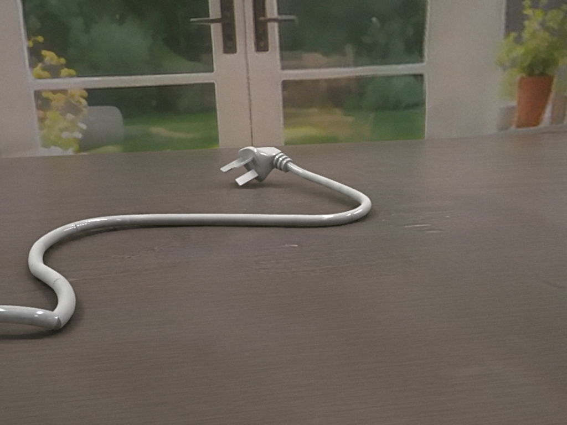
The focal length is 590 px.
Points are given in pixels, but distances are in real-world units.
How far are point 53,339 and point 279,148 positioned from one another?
504mm

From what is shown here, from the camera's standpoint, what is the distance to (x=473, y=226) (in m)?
0.363

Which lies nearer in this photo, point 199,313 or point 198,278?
point 199,313

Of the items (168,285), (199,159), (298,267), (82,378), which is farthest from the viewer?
(199,159)

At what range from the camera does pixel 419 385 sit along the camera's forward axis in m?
0.184

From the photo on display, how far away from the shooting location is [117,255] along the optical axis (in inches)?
12.27

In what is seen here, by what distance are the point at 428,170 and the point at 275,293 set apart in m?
0.333

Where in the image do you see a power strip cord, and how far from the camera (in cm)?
[35, 268], 27.5 cm

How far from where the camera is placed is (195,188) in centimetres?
47.9

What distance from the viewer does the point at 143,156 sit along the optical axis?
0.645 m

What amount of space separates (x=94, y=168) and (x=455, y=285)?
0.412 m

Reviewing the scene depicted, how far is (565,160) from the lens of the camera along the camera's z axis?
0.601 meters

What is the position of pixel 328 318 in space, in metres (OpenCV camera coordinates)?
(0.018, 0.042, 0.233)

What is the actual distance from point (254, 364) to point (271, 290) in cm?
6.7

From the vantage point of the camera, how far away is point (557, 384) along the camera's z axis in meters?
0.184

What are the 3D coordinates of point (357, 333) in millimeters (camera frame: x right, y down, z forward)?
(28, 45, 220)

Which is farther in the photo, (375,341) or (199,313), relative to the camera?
(199,313)

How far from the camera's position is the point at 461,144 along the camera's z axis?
72.5cm
